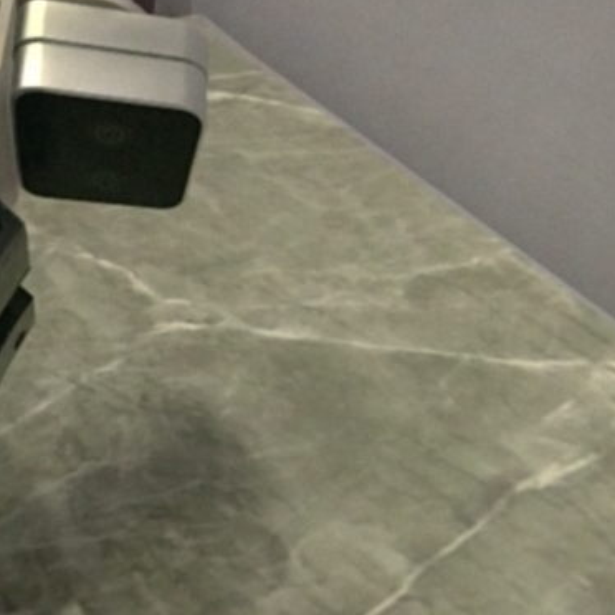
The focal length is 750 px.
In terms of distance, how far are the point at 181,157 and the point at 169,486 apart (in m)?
0.11

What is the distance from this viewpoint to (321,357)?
283 mm

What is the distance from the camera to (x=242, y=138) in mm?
419

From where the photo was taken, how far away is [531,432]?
10.20 inches

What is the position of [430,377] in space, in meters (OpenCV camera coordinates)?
(0.044, 0.026, 0.277)

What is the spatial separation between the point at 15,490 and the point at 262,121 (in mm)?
272

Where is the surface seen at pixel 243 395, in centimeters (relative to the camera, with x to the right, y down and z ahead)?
(-2.3, 3.2, 26.5)

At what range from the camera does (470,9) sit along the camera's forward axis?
1.146ft

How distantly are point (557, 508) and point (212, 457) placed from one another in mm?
109

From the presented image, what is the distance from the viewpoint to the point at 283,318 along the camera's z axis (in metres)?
0.30

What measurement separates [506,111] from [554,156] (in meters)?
0.03

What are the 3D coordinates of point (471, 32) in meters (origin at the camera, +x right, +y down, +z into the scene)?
(0.071, -0.119, 0.352)

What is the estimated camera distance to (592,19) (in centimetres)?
29.8

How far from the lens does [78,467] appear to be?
0.23 metres

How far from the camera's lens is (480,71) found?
0.35 meters

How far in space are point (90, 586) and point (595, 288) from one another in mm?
235

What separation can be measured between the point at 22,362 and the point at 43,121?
136 millimetres

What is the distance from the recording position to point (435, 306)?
310mm
